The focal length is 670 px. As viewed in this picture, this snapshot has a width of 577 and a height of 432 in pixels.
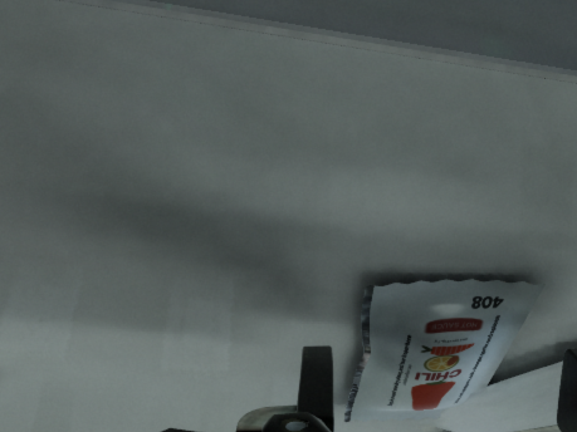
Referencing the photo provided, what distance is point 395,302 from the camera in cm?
16.3

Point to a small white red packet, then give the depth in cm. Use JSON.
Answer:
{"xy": [424, 323], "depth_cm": 16.7}

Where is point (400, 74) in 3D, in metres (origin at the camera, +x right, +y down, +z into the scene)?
(0.018, -0.023, 0.111)

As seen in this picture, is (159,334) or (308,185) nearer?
(308,185)

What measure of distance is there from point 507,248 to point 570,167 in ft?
0.092

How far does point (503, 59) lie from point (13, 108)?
8.3 centimetres

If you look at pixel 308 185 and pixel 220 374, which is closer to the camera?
pixel 308 185

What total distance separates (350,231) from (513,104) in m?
0.046

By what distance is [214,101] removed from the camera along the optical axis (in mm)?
117

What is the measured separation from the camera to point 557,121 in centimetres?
11.8

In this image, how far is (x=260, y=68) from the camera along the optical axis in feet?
0.363

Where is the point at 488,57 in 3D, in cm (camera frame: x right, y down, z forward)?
(3.2, -2.5, 10.9)

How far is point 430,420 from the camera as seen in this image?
227 mm

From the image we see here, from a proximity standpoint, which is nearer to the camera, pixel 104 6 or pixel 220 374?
pixel 104 6

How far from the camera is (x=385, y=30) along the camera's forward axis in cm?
10.8

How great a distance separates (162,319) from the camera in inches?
7.12

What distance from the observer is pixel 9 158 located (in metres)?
0.130

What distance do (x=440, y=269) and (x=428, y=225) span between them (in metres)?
0.019
